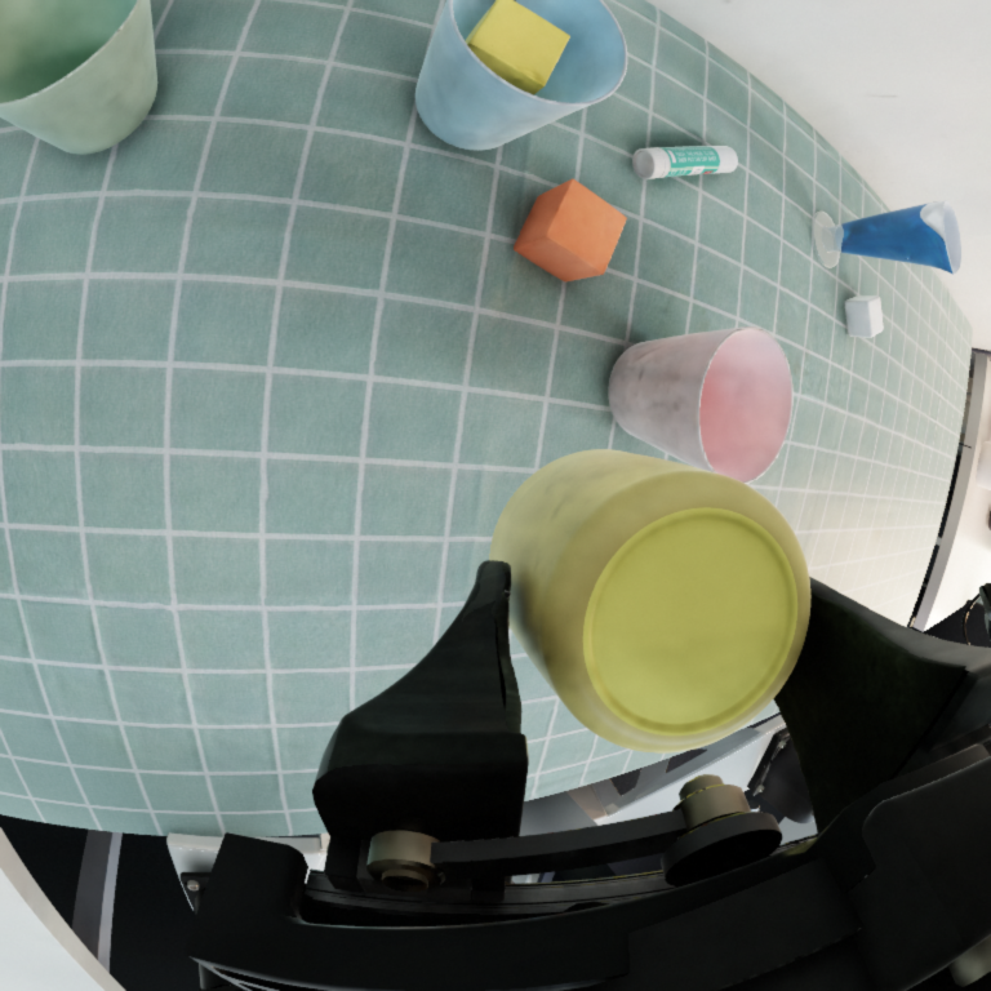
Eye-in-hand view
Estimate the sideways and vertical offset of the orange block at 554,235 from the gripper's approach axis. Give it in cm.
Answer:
left by 0.9 cm, up by 9.4 cm
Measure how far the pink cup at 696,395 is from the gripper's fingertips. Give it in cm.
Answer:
11.5 cm
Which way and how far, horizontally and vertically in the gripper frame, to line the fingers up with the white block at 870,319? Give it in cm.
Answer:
right by 29.6 cm, up by 7.5 cm
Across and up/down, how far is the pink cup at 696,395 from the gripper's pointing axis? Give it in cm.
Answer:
right by 5.0 cm, up by 2.8 cm
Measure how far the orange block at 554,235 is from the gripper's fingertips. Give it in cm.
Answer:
16.3 cm
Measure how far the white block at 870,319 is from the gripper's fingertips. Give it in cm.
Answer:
40.8 cm
